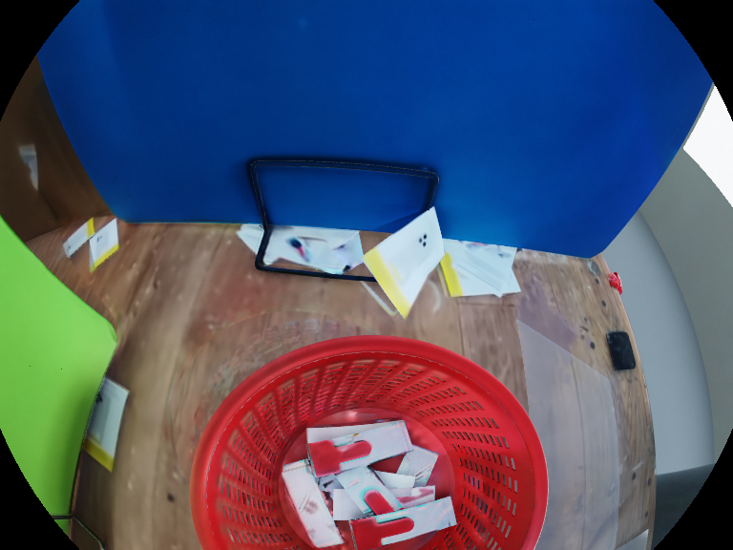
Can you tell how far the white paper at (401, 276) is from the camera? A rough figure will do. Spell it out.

twenty-one centimetres

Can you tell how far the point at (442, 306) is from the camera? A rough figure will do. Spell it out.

twenty-three centimetres

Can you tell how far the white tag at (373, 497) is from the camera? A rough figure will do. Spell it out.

thirteen centimetres

